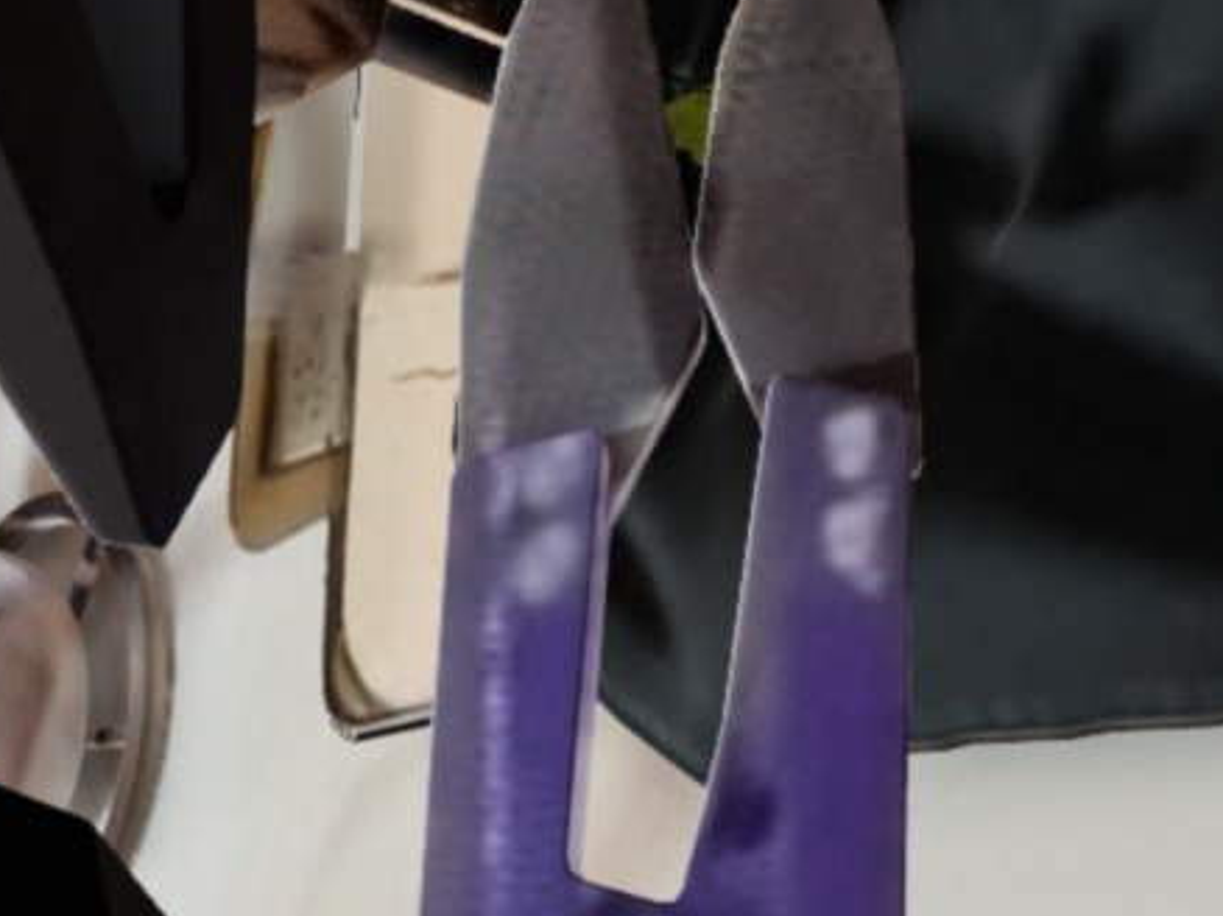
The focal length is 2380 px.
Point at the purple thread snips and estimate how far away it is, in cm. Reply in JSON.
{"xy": [571, 308], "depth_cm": 13.4}
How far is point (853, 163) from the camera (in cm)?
13.6
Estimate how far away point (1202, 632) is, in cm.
22.1
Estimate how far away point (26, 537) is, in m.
0.417
